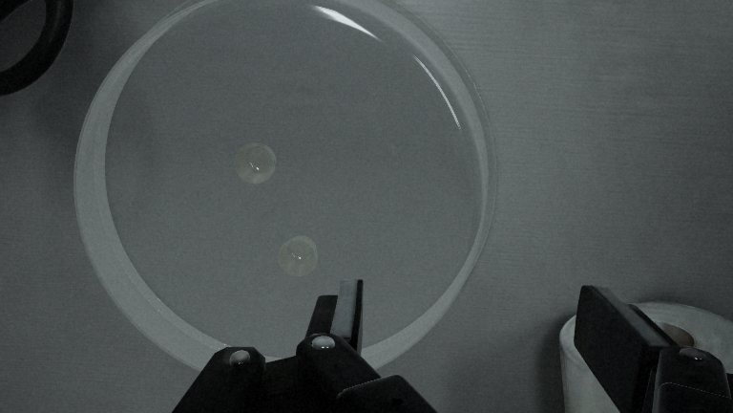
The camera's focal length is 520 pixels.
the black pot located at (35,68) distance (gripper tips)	19.5 centimetres
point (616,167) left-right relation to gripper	right
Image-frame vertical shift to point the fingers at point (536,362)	down
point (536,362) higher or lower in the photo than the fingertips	lower
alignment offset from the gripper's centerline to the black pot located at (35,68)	left: 17.0 centimetres, up: 7.1 centimetres
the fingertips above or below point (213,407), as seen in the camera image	above
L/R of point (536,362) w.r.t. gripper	right
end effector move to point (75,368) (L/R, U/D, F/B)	left: 24.2 centimetres, down: 13.5 centimetres, forward: 16.9 centimetres
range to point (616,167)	33.3 centimetres
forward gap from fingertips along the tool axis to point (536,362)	17.1 centimetres
